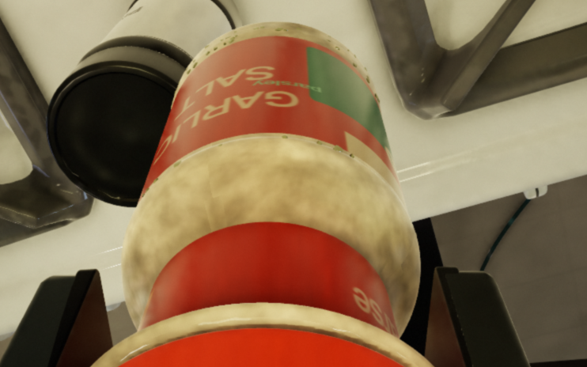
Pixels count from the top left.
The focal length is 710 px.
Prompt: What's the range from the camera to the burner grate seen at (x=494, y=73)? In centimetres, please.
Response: Close to 28.5 cm.

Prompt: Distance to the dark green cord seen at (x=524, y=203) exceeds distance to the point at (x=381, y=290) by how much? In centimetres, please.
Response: 127.3 cm more distance.

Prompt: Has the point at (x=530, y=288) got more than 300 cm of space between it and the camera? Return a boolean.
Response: false

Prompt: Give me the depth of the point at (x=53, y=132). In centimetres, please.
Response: The point at (x=53, y=132) sits about 19.3 cm away.

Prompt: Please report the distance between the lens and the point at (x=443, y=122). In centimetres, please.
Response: Depth: 30.3 cm.

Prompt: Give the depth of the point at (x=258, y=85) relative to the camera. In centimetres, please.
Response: Somewhere near 11.5 cm.

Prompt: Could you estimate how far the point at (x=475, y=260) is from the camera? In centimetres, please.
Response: 145.2 cm, roughly.

